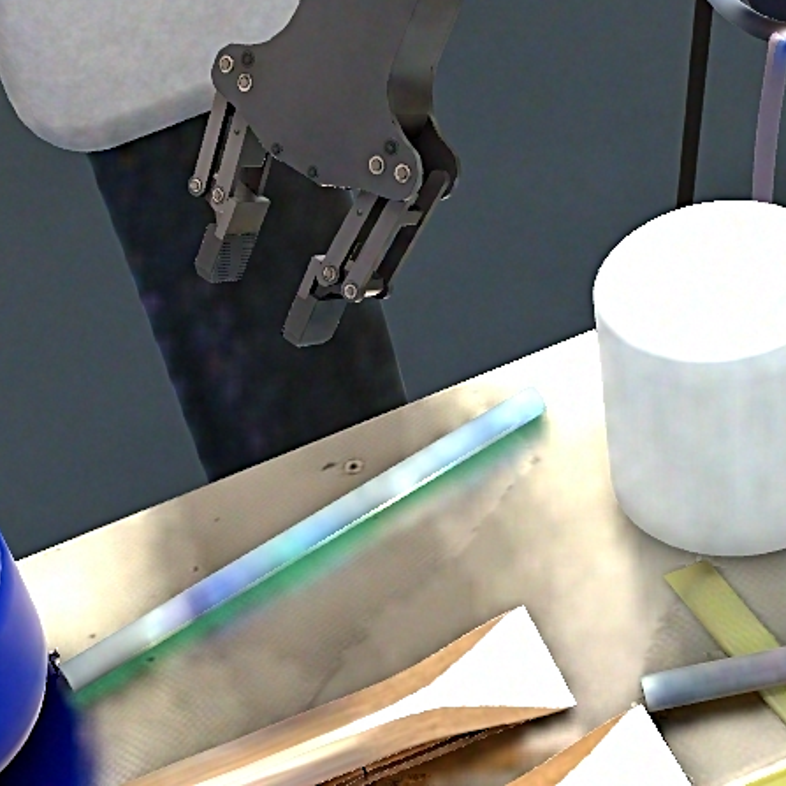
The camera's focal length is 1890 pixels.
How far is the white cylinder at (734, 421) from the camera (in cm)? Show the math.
Actual size ≈ 13.5 cm
Endpoints: (711, 202), (749, 555)
Size in the image = √((749 − 711)² + (555 − 202)²) = 355 px
Distance from the camera = focal length × actual size ÷ size in the image = 1890 × 13.5 ÷ 355 = 71.9 cm
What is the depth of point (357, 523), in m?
0.785
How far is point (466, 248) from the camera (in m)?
2.298
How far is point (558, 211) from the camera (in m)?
2.309
